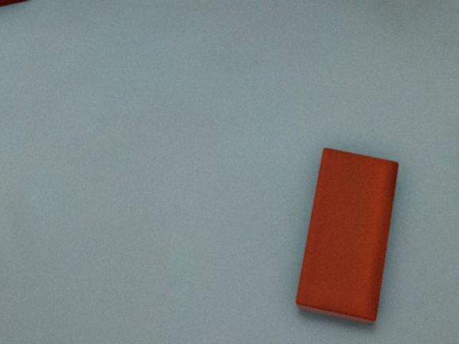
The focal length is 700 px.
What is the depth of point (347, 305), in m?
0.241
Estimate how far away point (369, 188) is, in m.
0.254
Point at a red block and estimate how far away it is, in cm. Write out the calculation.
Location: (346, 217)
Endpoints: (334, 317), (363, 155)
Size in the image = sqrt((363 - 334)^2 + (317 - 155)^2) = 165 px
True size: about 6.0 cm
Distance = focal length * true size / size in the image = 700 * 6.0 / 165 = 25.5 cm
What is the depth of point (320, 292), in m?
0.243
